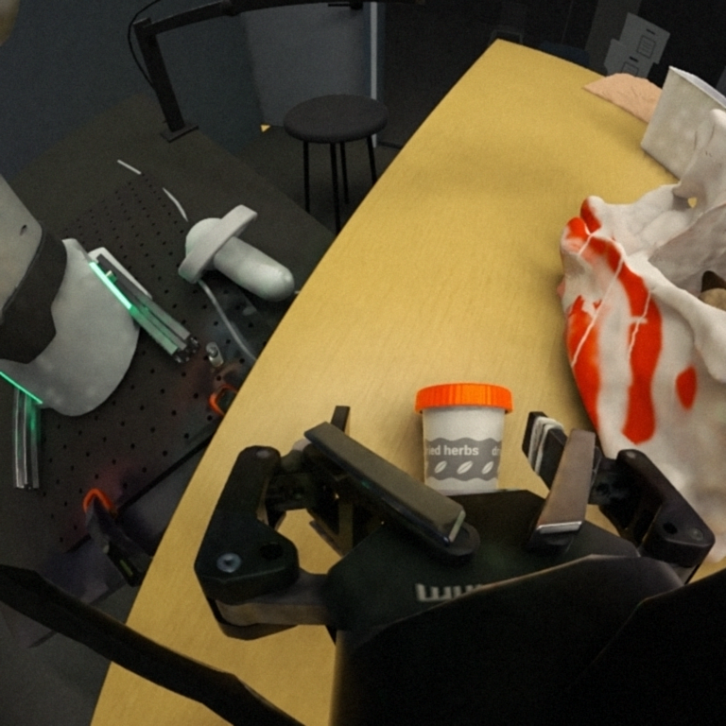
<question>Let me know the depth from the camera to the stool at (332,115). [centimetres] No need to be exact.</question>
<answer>Roughly 106 cm from the viewpoint.</answer>
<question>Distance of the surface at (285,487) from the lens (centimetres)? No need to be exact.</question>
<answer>Somewhere near 11 cm.</answer>
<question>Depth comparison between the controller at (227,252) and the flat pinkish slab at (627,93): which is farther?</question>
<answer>It would be the flat pinkish slab.</answer>
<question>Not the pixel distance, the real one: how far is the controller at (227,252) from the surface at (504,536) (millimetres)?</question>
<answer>That's roughly 302 mm.</answer>
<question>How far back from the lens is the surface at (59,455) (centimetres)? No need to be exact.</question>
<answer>Around 25 cm.</answer>
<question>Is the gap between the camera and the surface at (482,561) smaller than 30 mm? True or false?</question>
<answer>false</answer>
